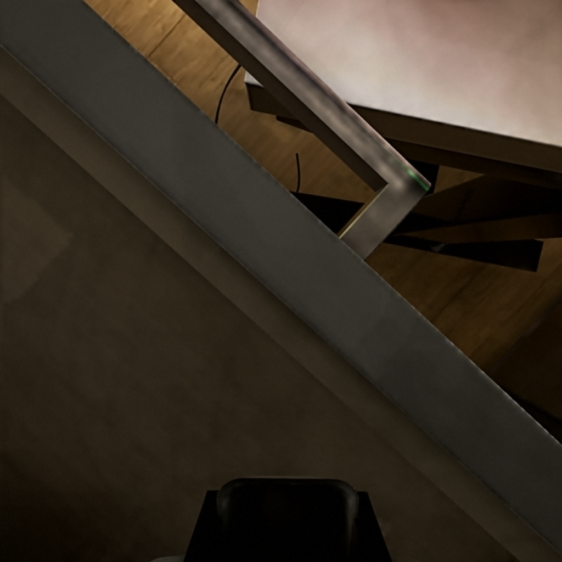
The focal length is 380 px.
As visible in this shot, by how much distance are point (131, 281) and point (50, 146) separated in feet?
0.262

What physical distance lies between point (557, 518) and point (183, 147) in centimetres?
12.0

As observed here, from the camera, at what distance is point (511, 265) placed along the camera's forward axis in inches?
33.53

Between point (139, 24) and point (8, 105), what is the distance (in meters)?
0.920

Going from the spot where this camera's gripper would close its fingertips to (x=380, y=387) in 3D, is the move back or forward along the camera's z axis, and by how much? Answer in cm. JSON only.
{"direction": "back", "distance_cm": 4.8}

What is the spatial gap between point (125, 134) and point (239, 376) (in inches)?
5.79

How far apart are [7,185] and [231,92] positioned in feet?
2.762

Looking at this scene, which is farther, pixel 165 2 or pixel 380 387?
pixel 165 2

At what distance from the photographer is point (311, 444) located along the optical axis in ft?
0.675

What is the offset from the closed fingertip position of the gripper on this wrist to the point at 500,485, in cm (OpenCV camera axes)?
(4.9, -3.5, -4.6)

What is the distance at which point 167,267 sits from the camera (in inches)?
7.83

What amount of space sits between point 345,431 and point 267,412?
0.144 ft

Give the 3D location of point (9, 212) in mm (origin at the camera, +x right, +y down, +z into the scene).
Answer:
(-140, -35, 196)

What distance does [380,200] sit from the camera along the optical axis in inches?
4.38

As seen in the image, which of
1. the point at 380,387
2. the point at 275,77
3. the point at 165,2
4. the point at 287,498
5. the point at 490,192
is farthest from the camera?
the point at 165,2

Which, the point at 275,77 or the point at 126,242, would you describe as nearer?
the point at 275,77

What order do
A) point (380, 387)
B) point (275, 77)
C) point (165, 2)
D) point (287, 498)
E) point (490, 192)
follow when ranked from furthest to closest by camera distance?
point (165, 2), point (490, 192), point (287, 498), point (275, 77), point (380, 387)

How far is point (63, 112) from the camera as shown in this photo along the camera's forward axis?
0.113 metres

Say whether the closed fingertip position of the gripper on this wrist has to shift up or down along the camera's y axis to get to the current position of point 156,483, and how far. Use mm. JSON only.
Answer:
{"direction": "down", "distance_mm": 28}

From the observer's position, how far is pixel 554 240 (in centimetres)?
96.1

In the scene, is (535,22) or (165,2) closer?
(535,22)

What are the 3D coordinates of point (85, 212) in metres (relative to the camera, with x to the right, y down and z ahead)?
(-0.101, -0.036, 0.197)

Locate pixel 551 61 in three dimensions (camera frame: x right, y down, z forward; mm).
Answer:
(111, -90, 155)

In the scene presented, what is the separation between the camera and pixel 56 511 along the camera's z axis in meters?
0.206

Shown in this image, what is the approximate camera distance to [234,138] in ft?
3.070

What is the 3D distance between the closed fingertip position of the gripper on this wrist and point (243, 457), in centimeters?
7.7

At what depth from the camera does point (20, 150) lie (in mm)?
194
